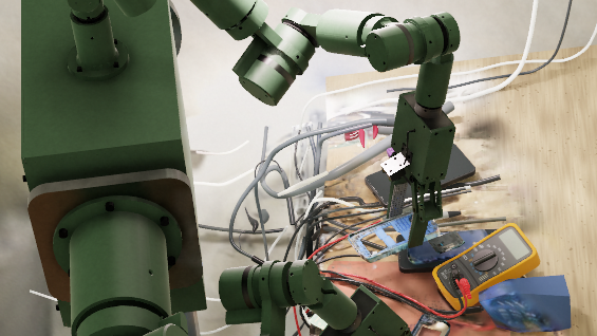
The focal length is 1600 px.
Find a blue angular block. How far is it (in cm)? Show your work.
Position in the image: (547, 313)
Endpoints: (483, 308), (570, 302)
Span in pixels = √((570 - 483)² + (308 - 302)²) = 87 px
Actual span ≈ 12.3 cm
Depth = focal length · actual span / span in pixels = 1600 · 12.3 / 87 = 226.2 cm
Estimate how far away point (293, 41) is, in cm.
230.4
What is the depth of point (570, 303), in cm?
228.1
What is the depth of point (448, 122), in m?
2.189
